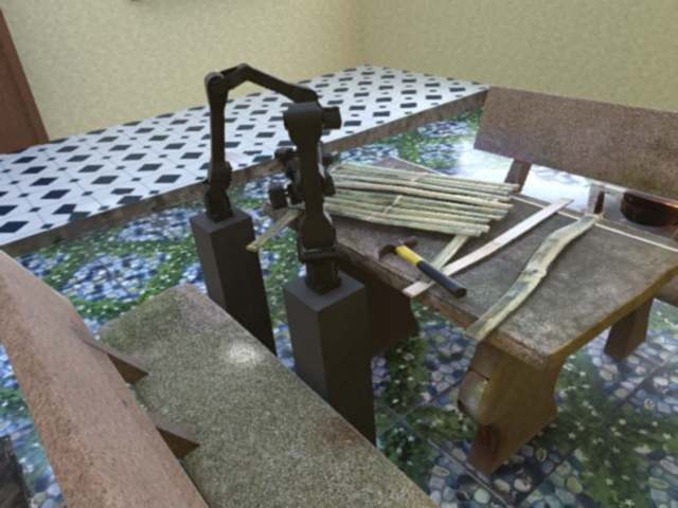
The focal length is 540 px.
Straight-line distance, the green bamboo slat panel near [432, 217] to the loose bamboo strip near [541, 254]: 30 centimeters.
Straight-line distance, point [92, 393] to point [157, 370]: 44 centimeters.
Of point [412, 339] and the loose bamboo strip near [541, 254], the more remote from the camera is point [412, 339].
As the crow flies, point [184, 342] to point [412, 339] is 87 centimeters.
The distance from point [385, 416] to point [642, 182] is 116 centimeters.
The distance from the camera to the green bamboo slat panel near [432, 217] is 143 centimeters.
